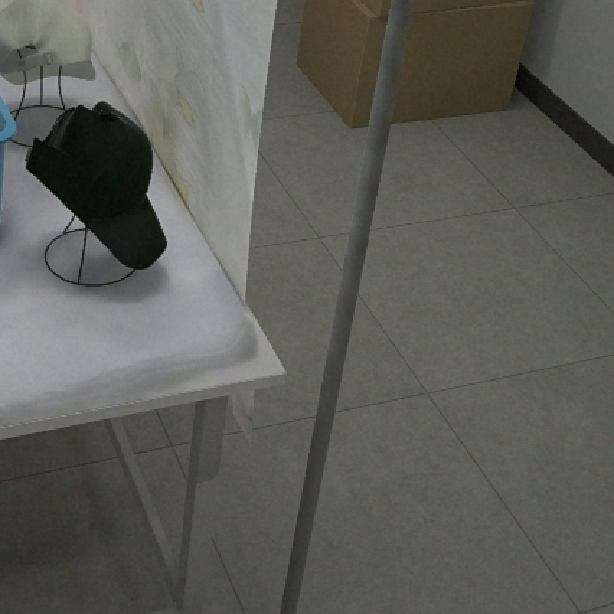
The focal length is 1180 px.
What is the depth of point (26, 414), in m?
1.449
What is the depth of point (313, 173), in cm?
333.9
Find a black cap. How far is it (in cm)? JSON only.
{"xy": [77, 156], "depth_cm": 157.3}
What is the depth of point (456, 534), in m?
2.308
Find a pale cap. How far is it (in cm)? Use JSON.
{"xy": [30, 28], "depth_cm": 181.0}
